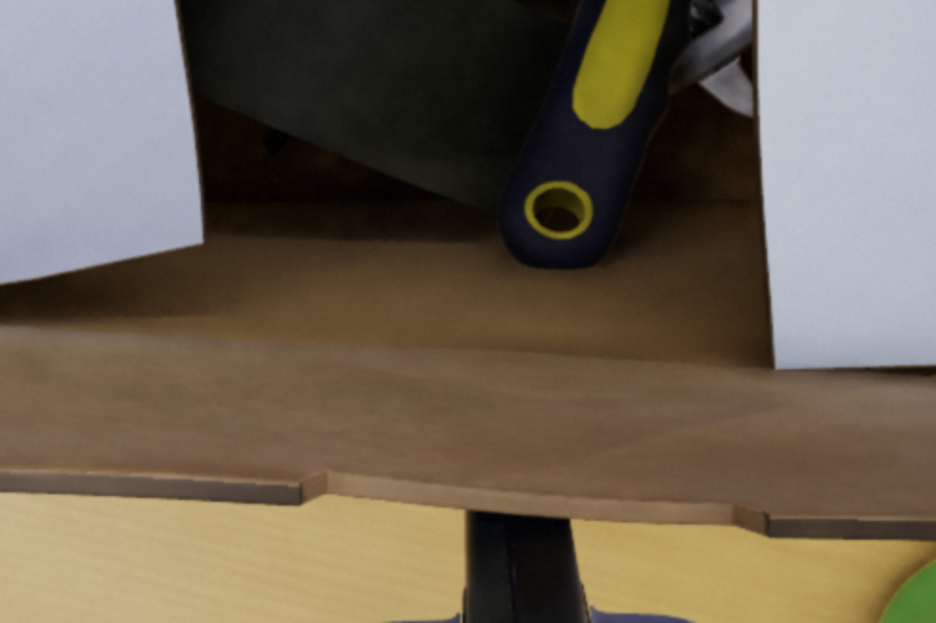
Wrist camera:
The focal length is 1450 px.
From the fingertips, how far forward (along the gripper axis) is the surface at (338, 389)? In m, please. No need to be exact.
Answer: It's 0.03 m.
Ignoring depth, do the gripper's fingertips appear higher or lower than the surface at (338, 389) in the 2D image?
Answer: In the 2D image, the gripper's fingertips appear lower than the surface at (338, 389).
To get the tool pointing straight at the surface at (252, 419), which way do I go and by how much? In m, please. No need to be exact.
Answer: 0.03 m to the left and 0.02 m up.
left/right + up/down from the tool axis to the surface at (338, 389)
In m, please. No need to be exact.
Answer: 0.02 m to the left and 0.01 m up in the gripper frame.
